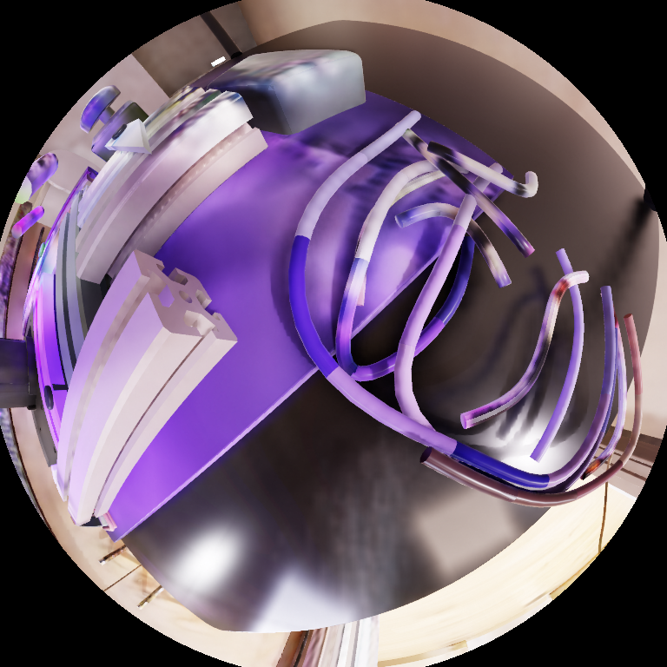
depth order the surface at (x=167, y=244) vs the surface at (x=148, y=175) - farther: the surface at (x=167, y=244)
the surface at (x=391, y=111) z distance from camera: 9 centimetres
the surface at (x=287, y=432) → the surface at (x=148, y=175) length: 13 centimetres
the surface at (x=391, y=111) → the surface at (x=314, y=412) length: 17 centimetres
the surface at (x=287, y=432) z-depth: 10 centimetres
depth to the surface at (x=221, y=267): 10 centimetres
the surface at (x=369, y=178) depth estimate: 9 centimetres
